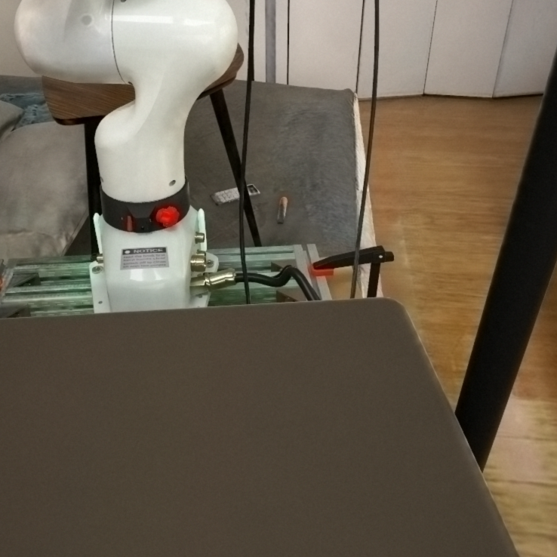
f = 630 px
(1) please estimate depth for point (x=152, y=545)
Solution: 40.1 centimeters
(2) If I'm looking through this camera, how far away is point (x=481, y=447)?
Solution: 54.7 centimeters
(3) Is the camera closer to point (x=109, y=119) than to point (x=252, y=90)? Yes or no?
Solution: yes
(4) Which is nearer to the camera, would you say: point (x=395, y=260) or point (x=250, y=392)?
Solution: point (x=250, y=392)
(5) Distance of point (x=458, y=207) from the lens?
Solution: 259.2 centimeters
